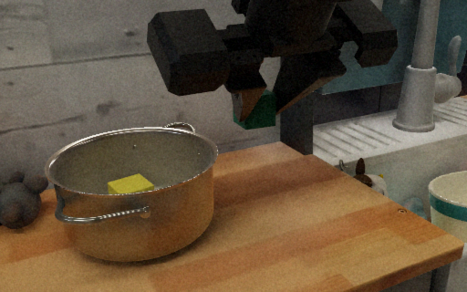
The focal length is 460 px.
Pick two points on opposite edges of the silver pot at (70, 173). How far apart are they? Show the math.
True span ≈ 10.9 cm
Edges: (56, 204), (213, 184)
Apparent span = √((213 - 56)² + (204 - 184)²) = 158 px
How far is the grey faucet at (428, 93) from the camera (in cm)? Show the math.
True span ≈ 7.8 cm
Edges: (419, 133), (435, 68)
Apparent span = √((435 - 419)² + (133 - 68)²) = 67 px
Depth = focal length · true span / apparent span = 460 · 7.8 / 67 = 53.6 cm
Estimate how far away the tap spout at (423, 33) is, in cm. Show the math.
True span ≈ 2.2 cm
Edges: (416, 32), (435, 35)
Apparent span = √((435 - 416)² + (35 - 32)²) = 19 px
Depth = focal length · true span / apparent span = 460 · 2.2 / 19 = 53.3 cm
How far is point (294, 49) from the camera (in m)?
0.316
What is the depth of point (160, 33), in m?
0.303
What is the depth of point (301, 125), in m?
0.499
